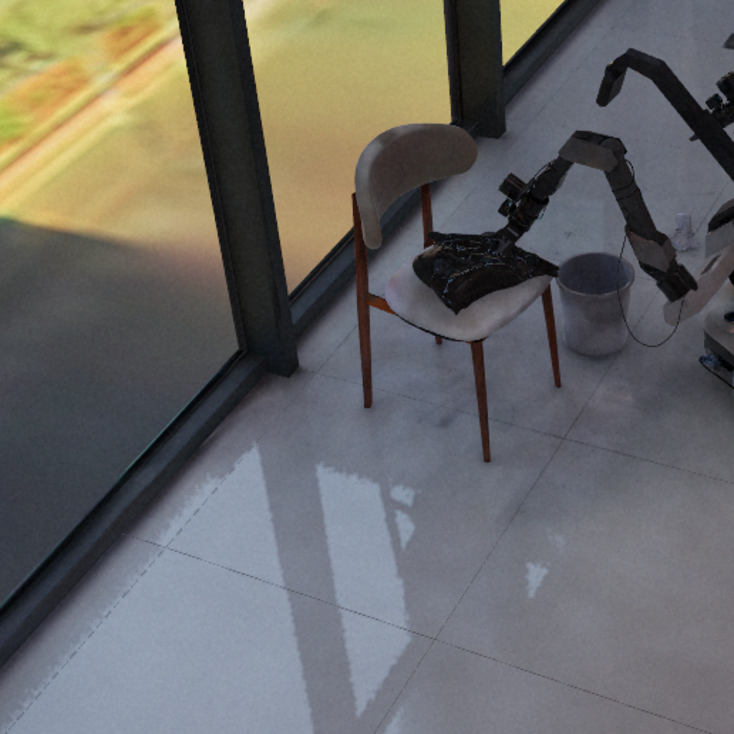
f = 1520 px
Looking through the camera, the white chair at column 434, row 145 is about 13 feet away.
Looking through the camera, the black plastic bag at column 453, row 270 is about 13 feet away.
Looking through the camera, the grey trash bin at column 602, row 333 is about 14 feet away.
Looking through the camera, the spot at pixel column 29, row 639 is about 12 feet away.
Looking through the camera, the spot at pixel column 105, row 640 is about 12 feet away.
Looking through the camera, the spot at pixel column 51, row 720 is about 12 feet away.
